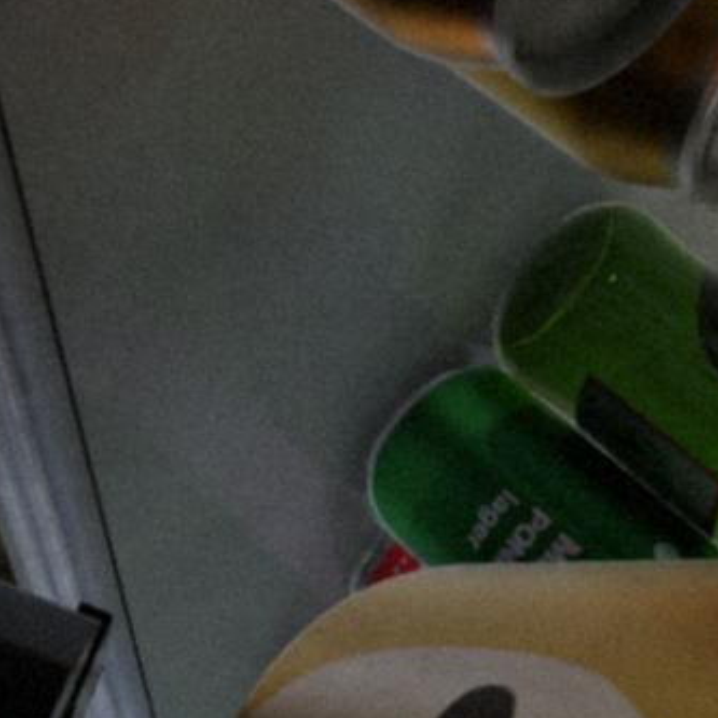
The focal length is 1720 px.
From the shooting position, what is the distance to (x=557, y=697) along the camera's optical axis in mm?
136

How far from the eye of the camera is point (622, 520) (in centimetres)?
52.0

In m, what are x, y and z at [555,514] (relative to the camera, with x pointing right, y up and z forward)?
(0.059, -0.047, 0.522)

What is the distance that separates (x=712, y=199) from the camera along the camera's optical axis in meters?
0.325

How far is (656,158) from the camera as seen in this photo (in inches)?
12.19

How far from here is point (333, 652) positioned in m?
0.178

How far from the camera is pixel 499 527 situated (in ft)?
1.729

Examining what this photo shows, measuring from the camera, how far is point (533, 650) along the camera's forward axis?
0.481 feet

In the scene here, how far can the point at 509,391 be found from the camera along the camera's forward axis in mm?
555

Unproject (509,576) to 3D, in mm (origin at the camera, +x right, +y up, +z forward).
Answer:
(15, -22, 172)

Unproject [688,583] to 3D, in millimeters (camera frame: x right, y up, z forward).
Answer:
(27, -19, 143)

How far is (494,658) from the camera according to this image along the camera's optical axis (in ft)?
0.492
